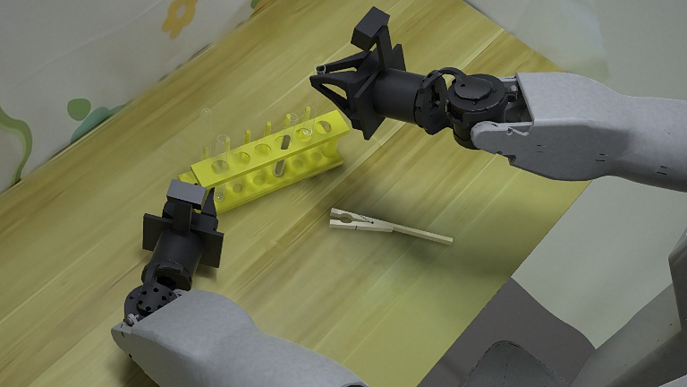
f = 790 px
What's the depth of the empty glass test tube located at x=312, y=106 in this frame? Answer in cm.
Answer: 101.2
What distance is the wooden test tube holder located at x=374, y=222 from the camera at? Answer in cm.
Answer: 113.6
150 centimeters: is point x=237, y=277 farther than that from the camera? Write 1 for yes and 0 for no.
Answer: 0
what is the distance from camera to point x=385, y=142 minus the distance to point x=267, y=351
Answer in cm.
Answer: 47.7
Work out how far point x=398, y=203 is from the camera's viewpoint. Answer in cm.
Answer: 117.1
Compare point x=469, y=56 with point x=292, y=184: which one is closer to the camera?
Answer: point x=292, y=184
